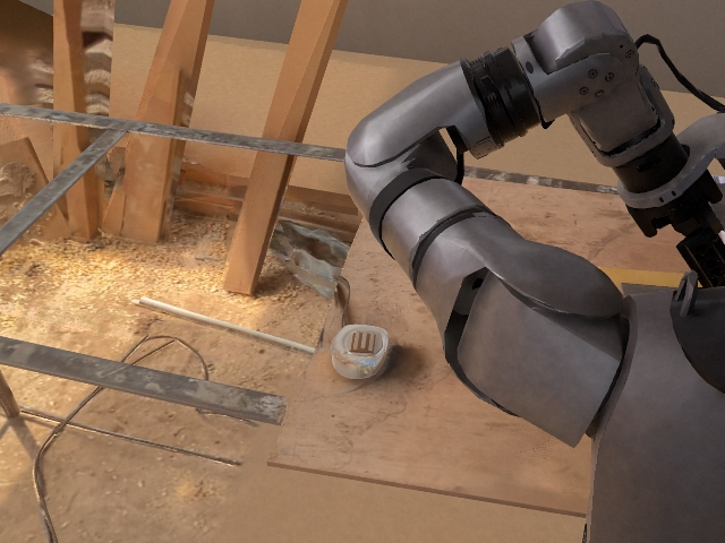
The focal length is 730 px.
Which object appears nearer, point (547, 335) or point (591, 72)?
point (547, 335)

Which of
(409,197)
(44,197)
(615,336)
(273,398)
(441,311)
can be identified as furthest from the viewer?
(44,197)

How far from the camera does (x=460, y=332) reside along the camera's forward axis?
1.407ft

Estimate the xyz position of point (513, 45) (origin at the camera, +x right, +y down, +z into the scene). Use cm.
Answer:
(10.0, -14.9, 48.1)

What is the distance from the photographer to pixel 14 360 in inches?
27.14

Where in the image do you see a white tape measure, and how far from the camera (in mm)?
[351,358], 647 mm

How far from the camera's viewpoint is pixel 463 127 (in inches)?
18.94

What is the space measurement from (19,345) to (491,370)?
52.0cm

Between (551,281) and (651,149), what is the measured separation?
0.723 feet

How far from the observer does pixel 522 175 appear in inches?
37.22

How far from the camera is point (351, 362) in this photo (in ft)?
2.117

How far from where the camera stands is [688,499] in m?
0.306

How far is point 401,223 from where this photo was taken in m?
0.438

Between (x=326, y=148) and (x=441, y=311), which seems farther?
(x=326, y=148)

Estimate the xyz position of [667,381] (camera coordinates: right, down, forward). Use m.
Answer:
(0.129, 0.047, 0.309)

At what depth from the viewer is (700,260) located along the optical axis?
533 mm

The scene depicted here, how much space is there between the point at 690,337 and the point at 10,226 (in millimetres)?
783

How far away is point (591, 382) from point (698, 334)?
0.051 meters
